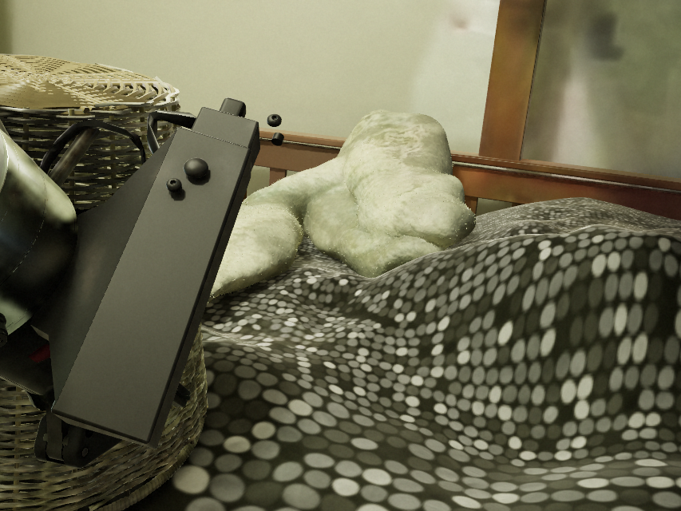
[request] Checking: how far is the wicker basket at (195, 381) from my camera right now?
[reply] Approximately 20.8in.
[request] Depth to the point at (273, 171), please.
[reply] I'd estimate 55.1in.
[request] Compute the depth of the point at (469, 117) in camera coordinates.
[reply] The point at (469, 117) sits about 53.8in away.
